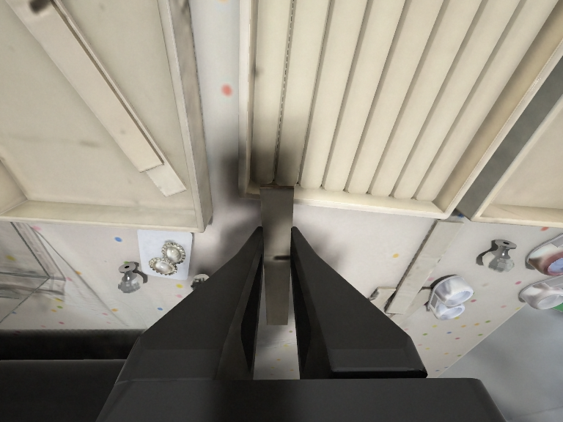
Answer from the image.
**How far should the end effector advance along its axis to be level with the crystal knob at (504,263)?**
18 mm

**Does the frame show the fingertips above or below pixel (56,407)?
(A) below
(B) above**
B

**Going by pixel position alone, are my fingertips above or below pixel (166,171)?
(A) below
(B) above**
A

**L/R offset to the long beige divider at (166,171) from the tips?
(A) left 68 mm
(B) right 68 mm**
A

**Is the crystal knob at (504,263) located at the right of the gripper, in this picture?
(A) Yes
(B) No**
A

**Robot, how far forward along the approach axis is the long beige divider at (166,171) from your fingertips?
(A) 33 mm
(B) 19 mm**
A

